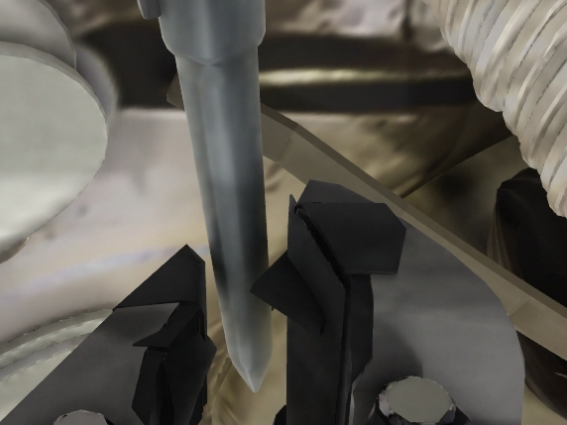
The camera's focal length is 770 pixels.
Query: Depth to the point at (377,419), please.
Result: 80 millimetres
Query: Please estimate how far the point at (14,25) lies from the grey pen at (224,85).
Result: 87 millimetres
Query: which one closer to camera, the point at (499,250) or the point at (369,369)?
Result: The point at (369,369)
